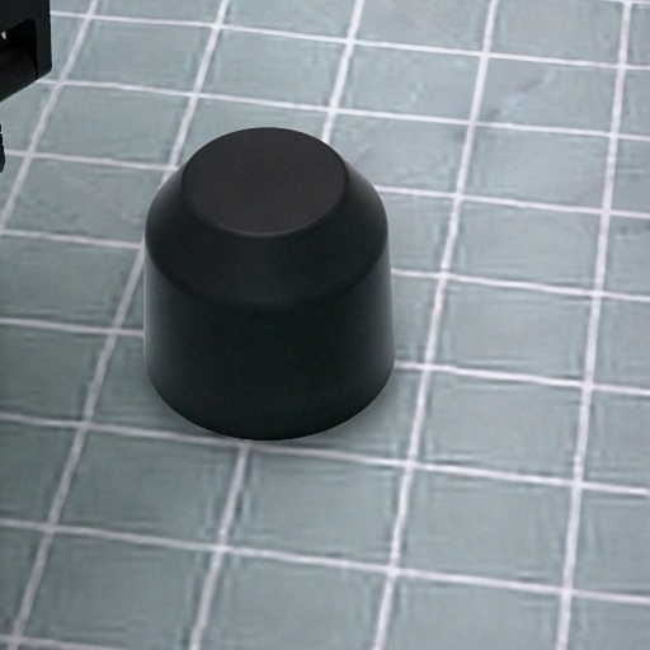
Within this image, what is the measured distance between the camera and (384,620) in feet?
1.863

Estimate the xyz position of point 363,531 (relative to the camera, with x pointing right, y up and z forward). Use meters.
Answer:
(0.011, -0.057, 0.590)

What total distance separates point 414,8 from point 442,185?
0.317 ft

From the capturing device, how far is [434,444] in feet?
2.008

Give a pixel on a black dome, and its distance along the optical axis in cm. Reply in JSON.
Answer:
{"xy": [269, 329], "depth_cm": 58.5}

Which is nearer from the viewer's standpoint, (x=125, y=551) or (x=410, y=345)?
(x=125, y=551)

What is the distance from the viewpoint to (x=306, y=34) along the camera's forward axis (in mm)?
749

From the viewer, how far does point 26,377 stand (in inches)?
24.86

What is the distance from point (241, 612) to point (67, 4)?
281mm

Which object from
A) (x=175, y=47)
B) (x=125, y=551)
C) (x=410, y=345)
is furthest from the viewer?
(x=175, y=47)

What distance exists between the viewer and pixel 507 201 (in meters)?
0.687

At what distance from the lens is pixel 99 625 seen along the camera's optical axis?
1.860ft

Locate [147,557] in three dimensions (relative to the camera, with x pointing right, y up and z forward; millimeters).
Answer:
(-49, -64, 583)

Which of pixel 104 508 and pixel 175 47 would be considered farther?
pixel 175 47

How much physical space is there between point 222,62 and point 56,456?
0.613 feet

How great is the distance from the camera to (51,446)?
0.612 metres

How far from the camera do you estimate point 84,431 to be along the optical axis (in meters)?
0.616

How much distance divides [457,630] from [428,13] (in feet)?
0.894
